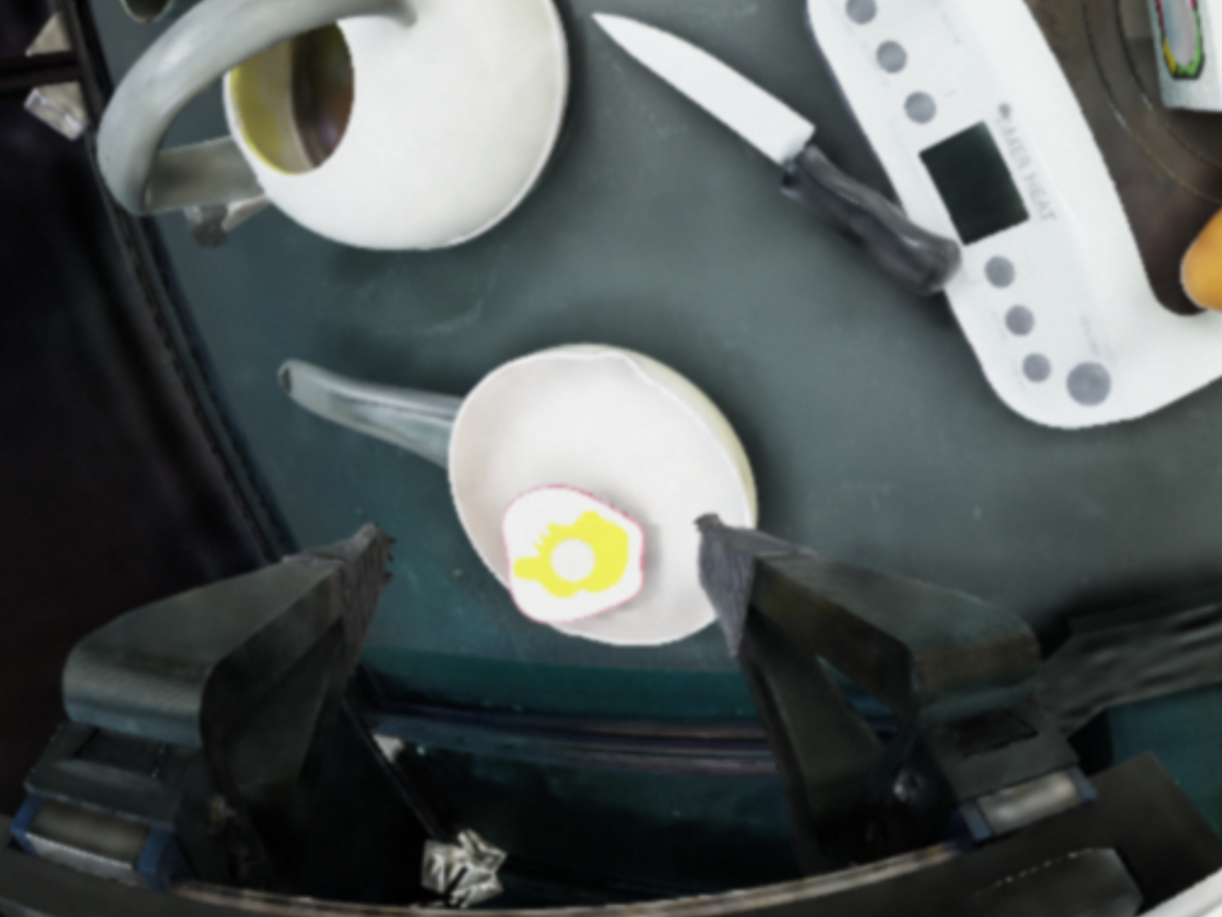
With the gripper opened to 3 inches, will the toy food at pixel column 575, row 556 fit between the fingers?
A: Yes B: No
Answer:
A
